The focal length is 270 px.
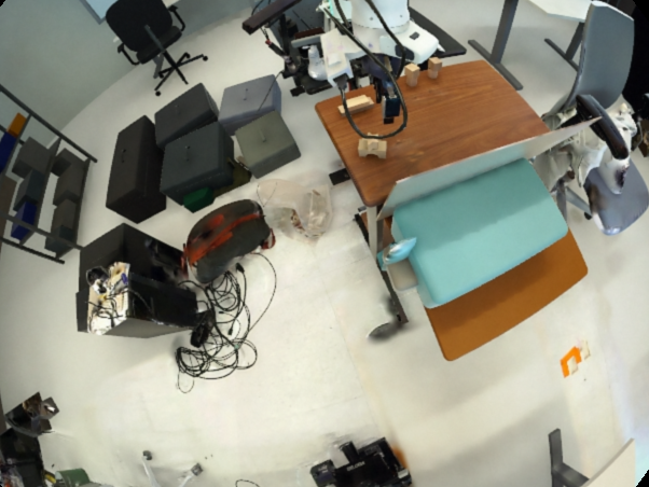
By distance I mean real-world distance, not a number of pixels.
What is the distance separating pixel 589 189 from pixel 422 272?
2.987ft

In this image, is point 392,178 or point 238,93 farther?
point 238,93

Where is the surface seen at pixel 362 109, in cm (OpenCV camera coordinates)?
(9.9, -34.2, 63.9)

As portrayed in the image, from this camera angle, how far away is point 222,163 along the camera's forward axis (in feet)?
4.630

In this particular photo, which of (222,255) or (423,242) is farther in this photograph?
(222,255)

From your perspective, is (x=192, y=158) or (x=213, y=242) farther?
(x=192, y=158)

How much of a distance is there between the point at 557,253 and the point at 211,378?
5.109 ft

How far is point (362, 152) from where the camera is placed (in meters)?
0.585

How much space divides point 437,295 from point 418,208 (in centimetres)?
18.2

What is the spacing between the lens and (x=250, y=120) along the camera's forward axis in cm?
157.4

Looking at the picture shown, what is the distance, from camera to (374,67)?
1.237ft

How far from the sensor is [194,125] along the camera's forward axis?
1536mm

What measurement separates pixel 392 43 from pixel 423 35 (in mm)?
55

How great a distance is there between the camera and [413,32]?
30.4 cm

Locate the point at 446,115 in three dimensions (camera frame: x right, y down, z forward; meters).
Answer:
(0.313, -0.325, 0.601)

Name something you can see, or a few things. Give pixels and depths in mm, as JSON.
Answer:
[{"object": "upright rectangular panel", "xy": [441, 174], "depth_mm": 428}, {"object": "grey chair", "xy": [587, 99], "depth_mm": 492}, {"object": "rucksack", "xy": [229, 231], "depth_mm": 1284}, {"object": "teal box", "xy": [511, 227], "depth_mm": 495}]

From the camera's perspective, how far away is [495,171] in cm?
53.9

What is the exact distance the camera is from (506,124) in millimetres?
567
